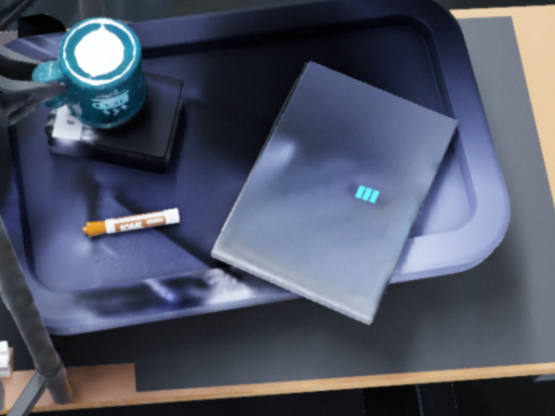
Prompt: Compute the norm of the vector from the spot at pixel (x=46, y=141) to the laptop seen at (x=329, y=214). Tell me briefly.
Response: Close to 1.2 ft.

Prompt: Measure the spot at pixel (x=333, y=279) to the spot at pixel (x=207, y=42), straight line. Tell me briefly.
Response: 1.2 ft or so.

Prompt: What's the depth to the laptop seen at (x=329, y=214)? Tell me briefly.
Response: Estimated at 4.4 ft.

